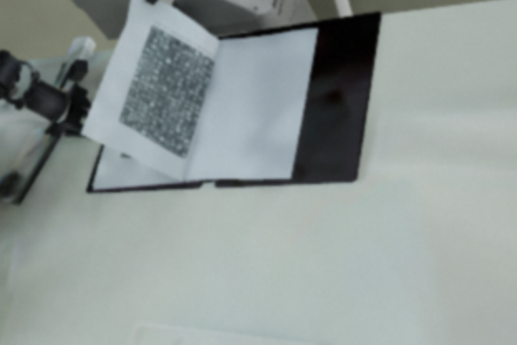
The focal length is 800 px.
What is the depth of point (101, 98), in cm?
127.4
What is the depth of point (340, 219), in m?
1.12
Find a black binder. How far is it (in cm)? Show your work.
Location: (232, 98)
Edge pixels: (98, 89), (366, 115)
Span in the image = sqrt((366 - 98)^2 + (115 - 89)^2) = 269 px
True span: about 42.0 cm
Distance from the camera = focal length * true span / span in the image = 800 * 42.0 / 269 = 124.9 cm
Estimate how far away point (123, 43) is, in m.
1.32
